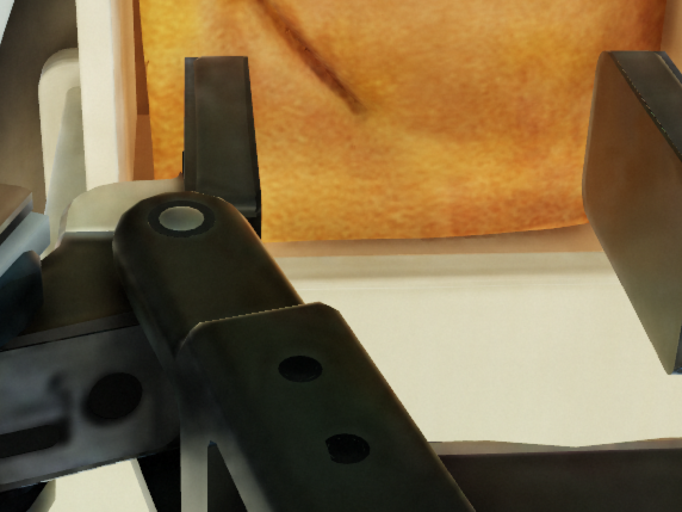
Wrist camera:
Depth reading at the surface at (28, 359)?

roughly 11.7 cm

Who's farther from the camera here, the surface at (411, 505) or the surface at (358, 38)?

the surface at (358, 38)

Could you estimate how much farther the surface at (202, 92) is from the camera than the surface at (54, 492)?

roughly 2.4 cm

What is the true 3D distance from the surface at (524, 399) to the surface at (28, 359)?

roughly 14.8 cm

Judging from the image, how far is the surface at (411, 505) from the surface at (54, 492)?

roughly 5.3 cm

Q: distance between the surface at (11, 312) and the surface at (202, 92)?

roughly 4.7 cm

